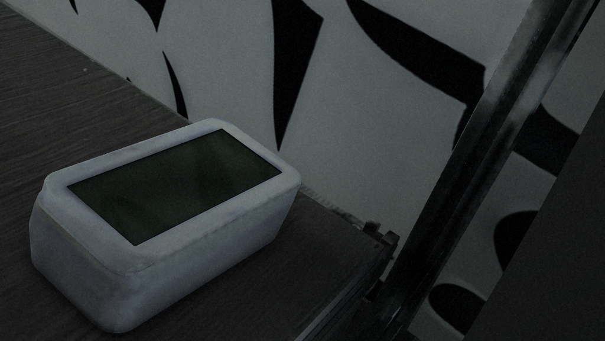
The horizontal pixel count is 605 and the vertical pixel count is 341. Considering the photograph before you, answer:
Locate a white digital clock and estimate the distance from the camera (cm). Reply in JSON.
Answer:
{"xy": [192, 221], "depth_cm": 31.6}

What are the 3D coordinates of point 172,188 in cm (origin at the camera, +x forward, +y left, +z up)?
(33.3, 6.6, -0.9)

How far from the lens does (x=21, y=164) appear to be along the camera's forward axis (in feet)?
1.251

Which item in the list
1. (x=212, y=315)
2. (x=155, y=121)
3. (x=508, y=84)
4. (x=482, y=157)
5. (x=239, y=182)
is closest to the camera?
(x=212, y=315)

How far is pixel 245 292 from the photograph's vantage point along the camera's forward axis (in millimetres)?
354

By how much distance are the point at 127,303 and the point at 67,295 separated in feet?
0.126

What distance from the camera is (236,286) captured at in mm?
355

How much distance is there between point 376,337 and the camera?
1.516 ft

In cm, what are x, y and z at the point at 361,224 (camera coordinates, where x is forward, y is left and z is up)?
(46.3, -4.2, -3.8)

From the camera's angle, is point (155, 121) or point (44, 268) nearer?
point (44, 268)

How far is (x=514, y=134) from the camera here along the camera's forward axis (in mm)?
394

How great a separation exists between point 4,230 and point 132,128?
12.8 centimetres

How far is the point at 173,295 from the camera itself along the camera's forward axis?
1.066 ft

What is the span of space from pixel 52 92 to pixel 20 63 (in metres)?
0.041

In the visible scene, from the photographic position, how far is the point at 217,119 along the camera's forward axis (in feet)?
1.303

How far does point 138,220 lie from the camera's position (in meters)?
0.307

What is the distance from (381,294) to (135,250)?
24.4 centimetres

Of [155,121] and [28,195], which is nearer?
[28,195]
